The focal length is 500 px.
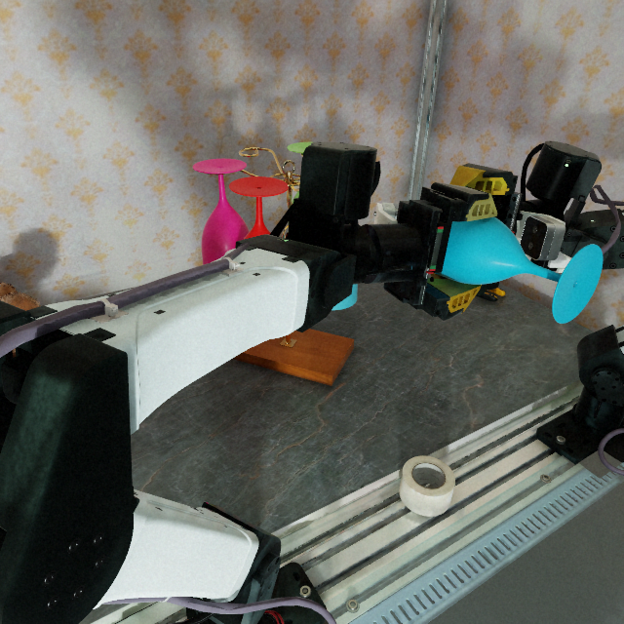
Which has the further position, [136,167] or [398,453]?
[136,167]

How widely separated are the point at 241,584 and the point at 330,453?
12.48 inches

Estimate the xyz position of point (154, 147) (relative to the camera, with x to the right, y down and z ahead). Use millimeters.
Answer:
(-318, -332, 1016)

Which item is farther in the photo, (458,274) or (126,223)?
(126,223)

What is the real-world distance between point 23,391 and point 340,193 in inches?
11.18

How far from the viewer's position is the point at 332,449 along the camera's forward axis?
716mm

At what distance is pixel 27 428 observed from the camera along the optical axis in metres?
0.190

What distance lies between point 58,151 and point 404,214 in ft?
2.400

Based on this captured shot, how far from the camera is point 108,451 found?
0.209 metres

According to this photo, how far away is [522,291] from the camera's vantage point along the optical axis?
1.218 metres

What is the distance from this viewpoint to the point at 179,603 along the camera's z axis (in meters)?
0.360

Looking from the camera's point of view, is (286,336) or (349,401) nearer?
(349,401)

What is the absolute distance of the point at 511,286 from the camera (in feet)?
4.075

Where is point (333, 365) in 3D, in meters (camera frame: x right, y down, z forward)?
(0.037, 0.090, 0.852)

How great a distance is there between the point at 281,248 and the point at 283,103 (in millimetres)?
849

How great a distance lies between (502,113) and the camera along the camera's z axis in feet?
3.751

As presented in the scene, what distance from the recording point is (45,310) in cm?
23.5
